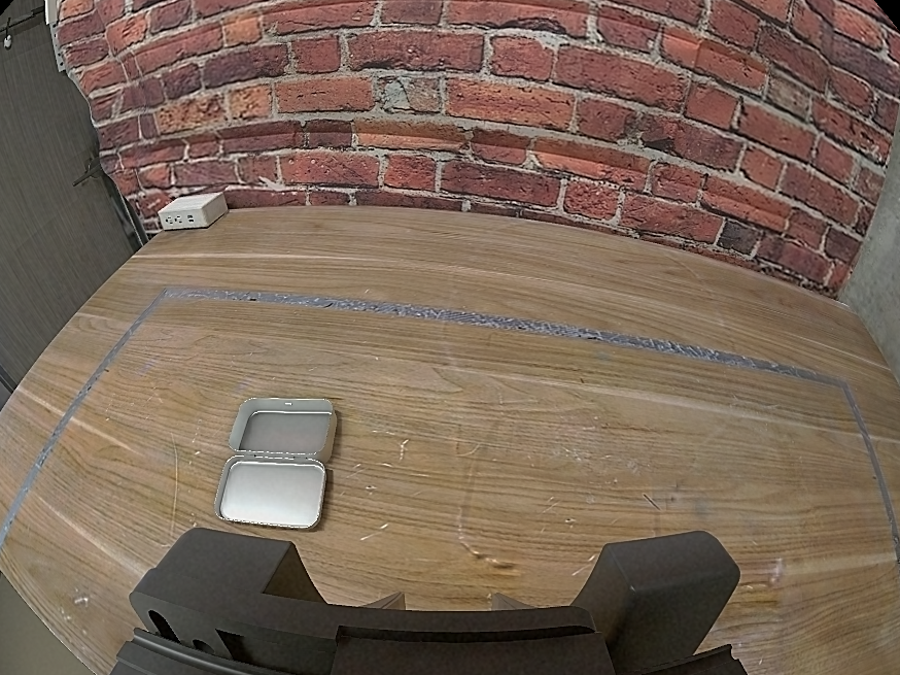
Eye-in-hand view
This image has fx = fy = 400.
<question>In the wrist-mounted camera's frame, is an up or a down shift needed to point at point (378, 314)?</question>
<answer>Up, in the image.</answer>
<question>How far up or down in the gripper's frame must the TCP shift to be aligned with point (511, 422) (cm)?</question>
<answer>The up/down offset of point (511, 422) from the tool axis, in the gripper's own frame, is 1.3 cm down.</answer>
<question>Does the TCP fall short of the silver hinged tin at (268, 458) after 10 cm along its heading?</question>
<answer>yes</answer>
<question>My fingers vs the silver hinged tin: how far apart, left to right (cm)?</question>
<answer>Best guess: 15.2 cm to the left.</answer>
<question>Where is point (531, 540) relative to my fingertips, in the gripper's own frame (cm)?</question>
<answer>The gripper should go 6.2 cm to the right, 7.0 cm down and 11.6 cm forward.</answer>
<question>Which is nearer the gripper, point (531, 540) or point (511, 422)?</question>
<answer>Point (531, 540) is the closer one.</answer>
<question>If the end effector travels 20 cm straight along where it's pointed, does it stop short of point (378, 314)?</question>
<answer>yes</answer>
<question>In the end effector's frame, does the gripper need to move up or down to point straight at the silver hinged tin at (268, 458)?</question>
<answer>Go down.</answer>
